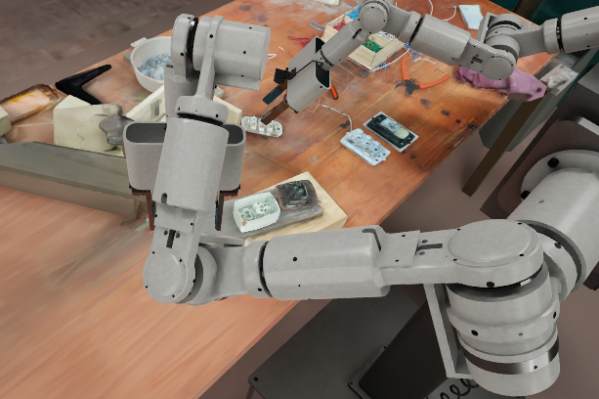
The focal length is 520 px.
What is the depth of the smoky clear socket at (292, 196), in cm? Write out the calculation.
True span ≈ 8.6 cm
Endpoints: (277, 199), (316, 192)
Span in pixels = sqrt((316 - 277)^2 + (199 - 192)^2) = 40 px
Depth = focal length * true span / span in pixels = 520 * 8.6 / 40 = 111.8 cm
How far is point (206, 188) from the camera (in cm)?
57.5
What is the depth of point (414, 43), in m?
1.04
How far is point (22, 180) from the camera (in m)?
1.07
